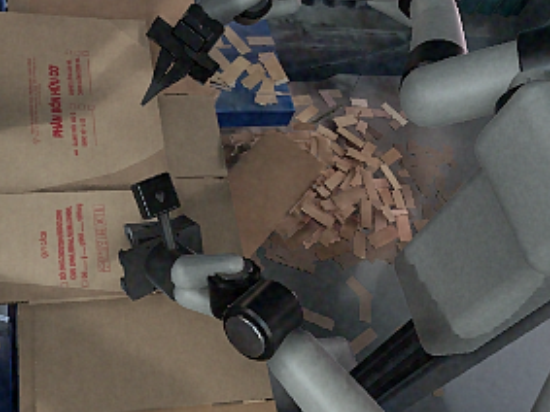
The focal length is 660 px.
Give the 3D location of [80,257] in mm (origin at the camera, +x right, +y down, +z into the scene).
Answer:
(-240, 64, 798)

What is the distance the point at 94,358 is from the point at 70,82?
41.5 centimetres

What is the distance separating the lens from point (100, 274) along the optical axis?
794 mm

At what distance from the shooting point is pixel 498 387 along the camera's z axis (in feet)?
6.939

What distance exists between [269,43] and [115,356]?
154.7 centimetres

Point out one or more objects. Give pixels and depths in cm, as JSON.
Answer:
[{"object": "brown cardboard sheet", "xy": [146, 356], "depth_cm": 76.4}]

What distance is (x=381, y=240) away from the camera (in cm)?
226.9

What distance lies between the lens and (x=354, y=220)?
2280 mm

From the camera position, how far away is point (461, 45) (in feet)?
3.008

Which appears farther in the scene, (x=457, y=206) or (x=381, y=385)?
(x=381, y=385)

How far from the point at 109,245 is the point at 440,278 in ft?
1.489

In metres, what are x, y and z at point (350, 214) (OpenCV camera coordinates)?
(0.260, 0.030, 2.318)

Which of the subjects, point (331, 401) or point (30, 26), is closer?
point (331, 401)

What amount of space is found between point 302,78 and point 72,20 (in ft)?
5.515

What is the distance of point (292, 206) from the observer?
223.4 centimetres

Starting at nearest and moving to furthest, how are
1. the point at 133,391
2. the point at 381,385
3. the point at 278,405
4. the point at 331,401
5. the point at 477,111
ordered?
the point at 331,401 → the point at 133,391 → the point at 477,111 → the point at 381,385 → the point at 278,405

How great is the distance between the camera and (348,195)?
7.658 feet

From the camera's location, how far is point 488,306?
851 mm
